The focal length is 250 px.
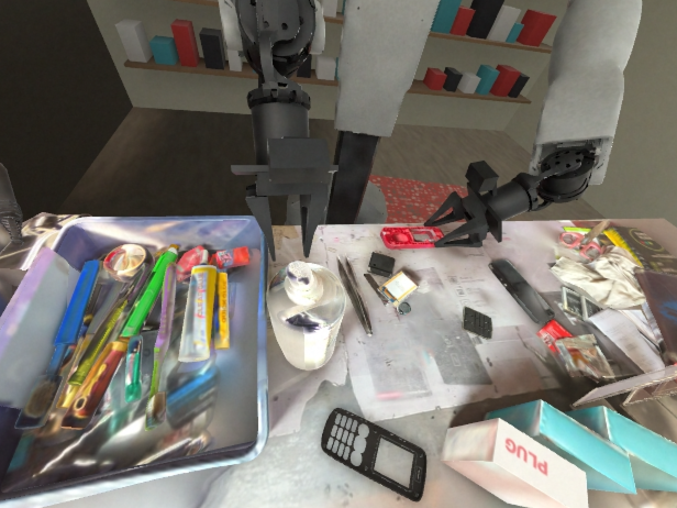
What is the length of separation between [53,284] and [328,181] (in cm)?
96.6

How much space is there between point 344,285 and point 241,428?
0.730 ft

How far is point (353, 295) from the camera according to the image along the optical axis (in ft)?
1.248

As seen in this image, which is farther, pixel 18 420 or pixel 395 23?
pixel 395 23

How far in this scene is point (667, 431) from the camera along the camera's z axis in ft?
1.110

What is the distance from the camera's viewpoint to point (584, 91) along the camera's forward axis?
0.410 meters

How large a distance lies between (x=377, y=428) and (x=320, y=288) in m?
0.191

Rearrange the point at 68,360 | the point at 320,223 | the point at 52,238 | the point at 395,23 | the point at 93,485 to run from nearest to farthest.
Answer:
the point at 93,485, the point at 68,360, the point at 52,238, the point at 395,23, the point at 320,223

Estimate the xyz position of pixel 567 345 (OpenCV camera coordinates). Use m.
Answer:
(0.331, 0.136, 0.387)

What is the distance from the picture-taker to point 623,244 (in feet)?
1.724

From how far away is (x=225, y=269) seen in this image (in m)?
0.369

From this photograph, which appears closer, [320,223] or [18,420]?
[18,420]

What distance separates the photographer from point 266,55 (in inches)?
7.98

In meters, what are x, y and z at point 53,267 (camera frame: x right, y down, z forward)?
(-0.333, 0.016, 0.272)

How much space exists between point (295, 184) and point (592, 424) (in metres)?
0.372

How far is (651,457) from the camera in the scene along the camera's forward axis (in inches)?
9.17

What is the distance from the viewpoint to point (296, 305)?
20.7cm
